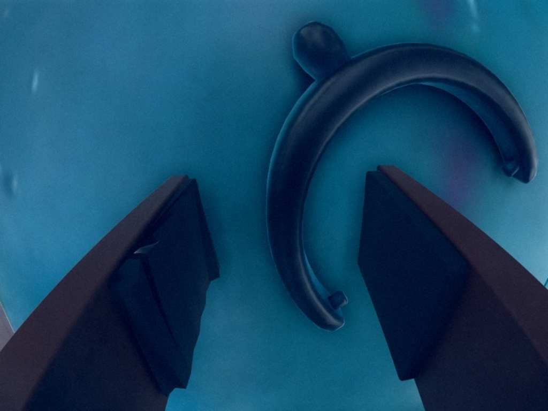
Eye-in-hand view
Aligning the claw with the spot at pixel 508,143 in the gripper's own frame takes 69 millimeters to the right and 22 millimeters up.
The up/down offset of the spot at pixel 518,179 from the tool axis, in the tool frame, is 11 millimeters up.
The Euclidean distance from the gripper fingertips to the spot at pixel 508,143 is 73 millimeters.
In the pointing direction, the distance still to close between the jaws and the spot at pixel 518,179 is 9 millimeters.
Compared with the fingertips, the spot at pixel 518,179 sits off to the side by 79 millimeters to the right.
